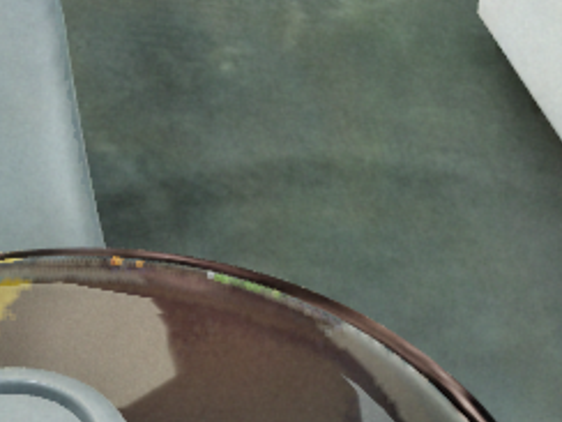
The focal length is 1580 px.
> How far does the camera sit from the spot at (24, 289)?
From where the picture was taken, the spot at (24, 289) is about 19.2 centimeters away.
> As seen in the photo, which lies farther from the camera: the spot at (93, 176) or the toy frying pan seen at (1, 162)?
Between the spot at (93, 176) and the toy frying pan seen at (1, 162), the greater distance from the camera belongs to the spot at (93, 176).
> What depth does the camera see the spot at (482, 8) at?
The estimated depth of the spot at (482, 8) from the camera is 30.1 centimeters.
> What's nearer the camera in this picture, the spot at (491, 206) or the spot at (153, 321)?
Between the spot at (153, 321) and the spot at (491, 206), the nearer to the camera turns out to be the spot at (153, 321).
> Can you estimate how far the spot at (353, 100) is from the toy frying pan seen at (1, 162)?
The estimated distance from the spot at (353, 100) to the toy frying pan seen at (1, 162) is 8.8 centimeters.
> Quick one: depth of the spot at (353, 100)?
The distance between the camera and the spot at (353, 100) comes out to 29.6 centimeters.
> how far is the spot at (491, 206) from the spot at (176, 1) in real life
As the crow flies, the spot at (176, 1) to the spot at (491, 206) is 8.9 centimeters.
